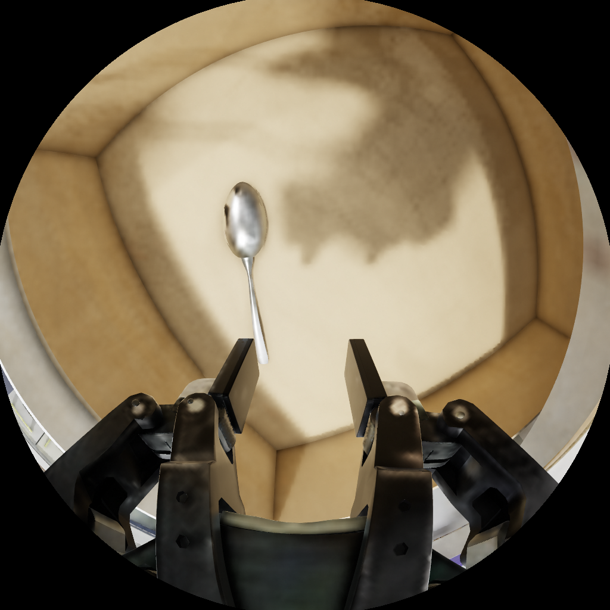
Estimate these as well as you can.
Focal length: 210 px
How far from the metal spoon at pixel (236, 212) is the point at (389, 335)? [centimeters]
17.0 centimeters
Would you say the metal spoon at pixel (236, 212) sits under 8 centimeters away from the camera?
No
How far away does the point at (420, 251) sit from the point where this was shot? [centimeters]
16.4 centimeters
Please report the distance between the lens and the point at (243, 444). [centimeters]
20.1 centimeters
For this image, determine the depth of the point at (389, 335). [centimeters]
19.2 centimeters
